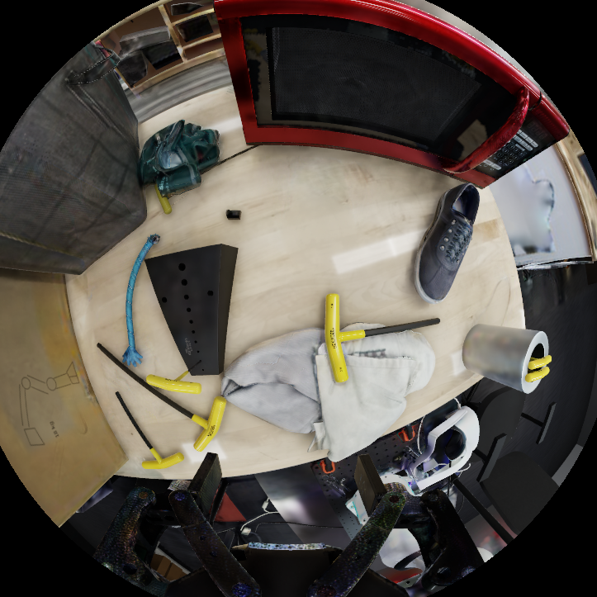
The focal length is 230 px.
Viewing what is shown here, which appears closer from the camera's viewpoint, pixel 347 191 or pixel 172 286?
pixel 172 286

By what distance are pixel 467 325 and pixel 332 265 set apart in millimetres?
297

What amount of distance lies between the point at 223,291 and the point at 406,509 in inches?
12.29

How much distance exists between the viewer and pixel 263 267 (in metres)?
0.337

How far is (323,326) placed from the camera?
1.118 ft

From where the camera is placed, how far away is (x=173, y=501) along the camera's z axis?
61 mm

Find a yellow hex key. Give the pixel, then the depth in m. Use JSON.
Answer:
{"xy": [176, 382], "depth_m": 0.222}

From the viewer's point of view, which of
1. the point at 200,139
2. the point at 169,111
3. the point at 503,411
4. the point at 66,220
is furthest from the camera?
the point at 503,411

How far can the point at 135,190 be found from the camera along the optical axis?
28.9 centimetres

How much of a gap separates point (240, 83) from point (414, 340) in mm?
445

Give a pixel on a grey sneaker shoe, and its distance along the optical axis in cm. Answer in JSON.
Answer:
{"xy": [440, 256], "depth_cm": 29.9}

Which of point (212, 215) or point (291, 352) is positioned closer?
point (291, 352)

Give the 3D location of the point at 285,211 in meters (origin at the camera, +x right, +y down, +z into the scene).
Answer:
(-0.020, -0.137, 0.339)

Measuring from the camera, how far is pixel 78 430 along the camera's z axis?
232mm

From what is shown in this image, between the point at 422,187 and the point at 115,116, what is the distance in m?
0.577

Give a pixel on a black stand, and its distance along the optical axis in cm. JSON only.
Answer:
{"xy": [206, 285], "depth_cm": 29.5}

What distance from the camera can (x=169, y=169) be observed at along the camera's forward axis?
0.278m

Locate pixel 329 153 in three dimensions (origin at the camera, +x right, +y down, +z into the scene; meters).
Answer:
(0.056, -0.257, 0.342)

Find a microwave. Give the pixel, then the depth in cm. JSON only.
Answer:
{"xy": [335, 61], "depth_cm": 14.5}

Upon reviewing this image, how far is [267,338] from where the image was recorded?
1.108 ft

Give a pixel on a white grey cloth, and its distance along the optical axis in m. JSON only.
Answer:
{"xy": [388, 372], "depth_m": 0.305}

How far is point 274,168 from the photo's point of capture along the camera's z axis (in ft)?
1.110
